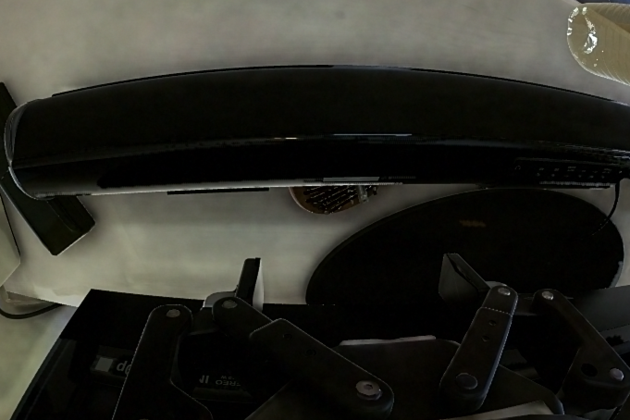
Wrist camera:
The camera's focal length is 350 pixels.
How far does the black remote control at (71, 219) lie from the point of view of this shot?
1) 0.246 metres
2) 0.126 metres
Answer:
1
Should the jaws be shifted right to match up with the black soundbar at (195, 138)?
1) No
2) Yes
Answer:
1
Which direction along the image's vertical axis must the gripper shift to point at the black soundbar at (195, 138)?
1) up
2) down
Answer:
1
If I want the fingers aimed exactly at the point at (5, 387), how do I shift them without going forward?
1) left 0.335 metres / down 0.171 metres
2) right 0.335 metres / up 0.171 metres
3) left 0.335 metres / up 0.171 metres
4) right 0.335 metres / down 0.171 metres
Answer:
1
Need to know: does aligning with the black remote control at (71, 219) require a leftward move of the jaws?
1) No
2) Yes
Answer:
2
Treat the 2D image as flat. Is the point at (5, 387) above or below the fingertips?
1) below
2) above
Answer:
1
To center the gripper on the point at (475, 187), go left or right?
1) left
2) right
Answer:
2
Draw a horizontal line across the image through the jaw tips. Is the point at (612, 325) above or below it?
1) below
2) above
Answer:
1
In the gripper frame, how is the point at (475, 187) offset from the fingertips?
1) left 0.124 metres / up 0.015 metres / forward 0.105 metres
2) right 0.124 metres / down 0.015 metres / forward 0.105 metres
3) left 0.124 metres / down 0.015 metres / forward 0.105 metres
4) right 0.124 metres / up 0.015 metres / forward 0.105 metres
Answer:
4
